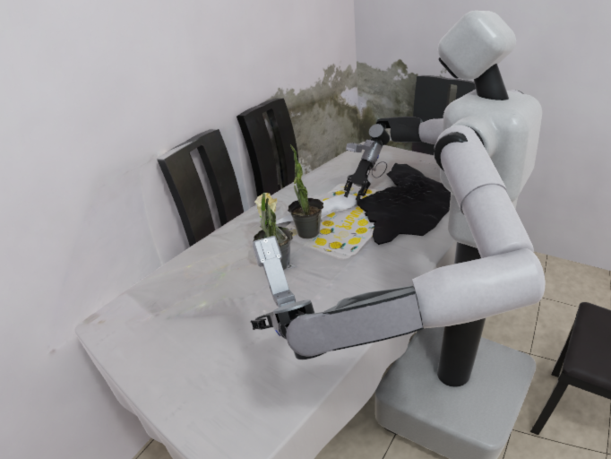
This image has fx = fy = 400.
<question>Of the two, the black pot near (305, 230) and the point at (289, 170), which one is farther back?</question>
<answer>My answer is the point at (289, 170).</answer>
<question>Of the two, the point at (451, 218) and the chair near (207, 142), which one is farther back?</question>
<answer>My answer is the chair near (207, 142).</answer>
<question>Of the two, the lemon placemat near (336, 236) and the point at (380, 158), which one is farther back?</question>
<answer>My answer is the point at (380, 158).</answer>
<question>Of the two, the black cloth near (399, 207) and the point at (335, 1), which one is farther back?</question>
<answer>My answer is the point at (335, 1).</answer>
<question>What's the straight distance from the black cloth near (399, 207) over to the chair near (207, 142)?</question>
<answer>roughly 0.75 meters</answer>
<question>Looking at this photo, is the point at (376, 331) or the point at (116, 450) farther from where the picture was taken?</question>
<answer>The point at (116, 450) is the farther one.</answer>
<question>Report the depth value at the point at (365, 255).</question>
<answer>Roughly 1.22 meters.</answer>
